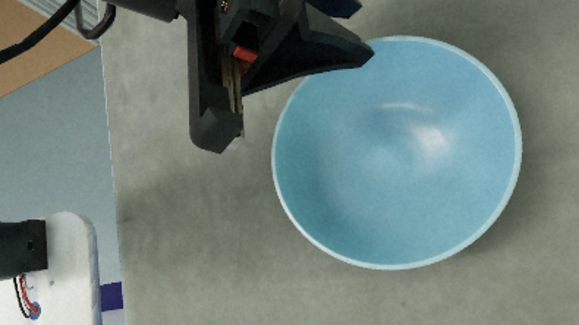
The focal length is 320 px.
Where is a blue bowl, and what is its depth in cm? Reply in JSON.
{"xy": [389, 122], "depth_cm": 23.1}
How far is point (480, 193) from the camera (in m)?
0.184
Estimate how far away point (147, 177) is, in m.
0.313
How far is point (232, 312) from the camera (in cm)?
26.5
